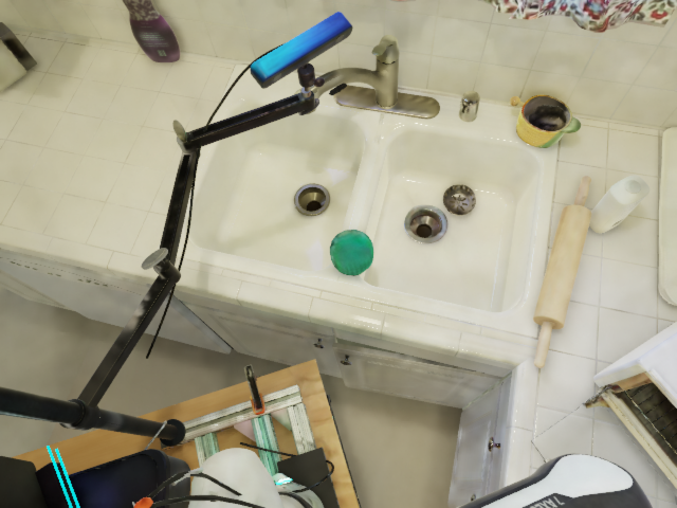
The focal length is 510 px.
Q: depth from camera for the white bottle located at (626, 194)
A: 0.98m or so.
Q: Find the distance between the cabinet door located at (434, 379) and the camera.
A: 1.37m from the camera.
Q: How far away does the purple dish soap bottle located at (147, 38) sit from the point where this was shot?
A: 1.30m.
